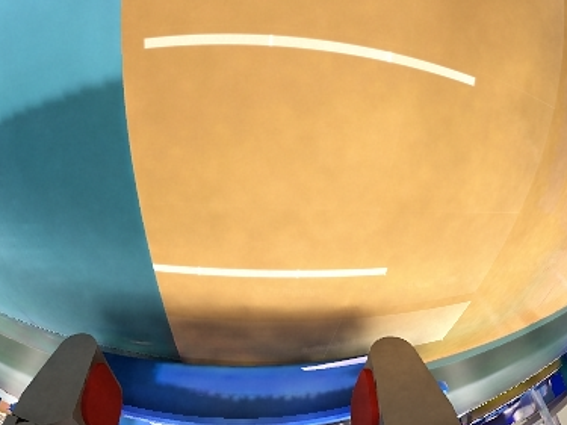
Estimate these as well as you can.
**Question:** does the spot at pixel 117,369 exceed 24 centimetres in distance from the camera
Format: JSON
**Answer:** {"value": false}

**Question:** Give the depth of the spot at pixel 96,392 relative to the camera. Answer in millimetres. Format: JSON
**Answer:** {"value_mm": 70}

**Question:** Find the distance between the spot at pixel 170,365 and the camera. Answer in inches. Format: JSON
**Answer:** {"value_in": 5.1}

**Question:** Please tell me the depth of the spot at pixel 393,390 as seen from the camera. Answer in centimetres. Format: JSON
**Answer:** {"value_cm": 7.5}

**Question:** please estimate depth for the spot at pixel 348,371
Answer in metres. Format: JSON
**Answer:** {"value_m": 0.130}

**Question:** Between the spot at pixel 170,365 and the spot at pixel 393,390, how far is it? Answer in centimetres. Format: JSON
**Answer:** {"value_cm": 11.6}

